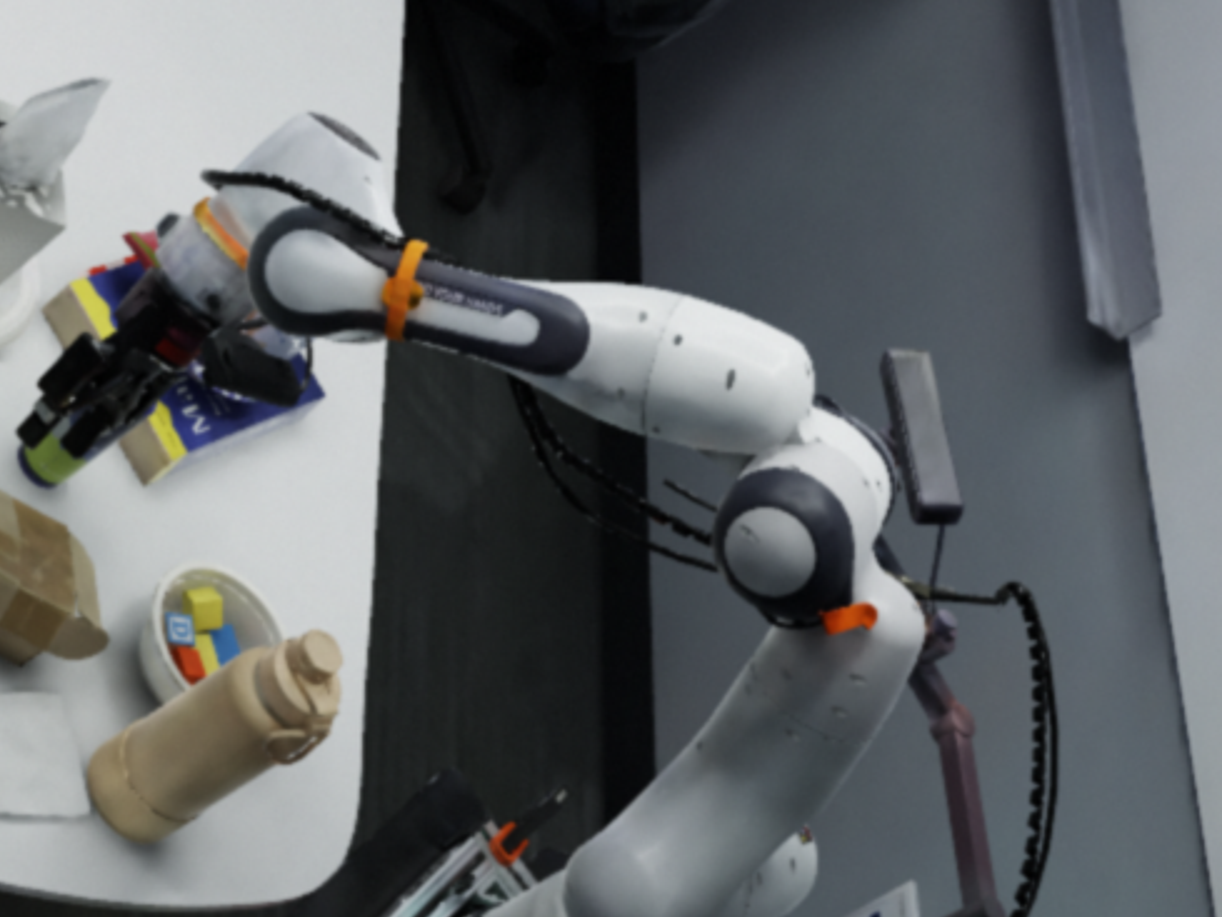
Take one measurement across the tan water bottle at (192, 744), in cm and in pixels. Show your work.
Real size ≈ 8.9 cm
Edges: (166, 704), (227, 796)
Size in the image = sqrt((227 - 166)^2 + (796 - 704)^2) = 110 px
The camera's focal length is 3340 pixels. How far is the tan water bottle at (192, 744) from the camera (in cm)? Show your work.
Distance = focal length * real size / size in the image = 3340 * 8.9 / 110 = 270.2 cm
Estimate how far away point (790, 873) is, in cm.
264.2
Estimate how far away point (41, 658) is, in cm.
280.0
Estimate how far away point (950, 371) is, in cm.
434.1
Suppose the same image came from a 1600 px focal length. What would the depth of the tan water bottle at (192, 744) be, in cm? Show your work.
Distance = focal length * real size / size in the image = 1600 * 8.9 / 110 = 129.5 cm
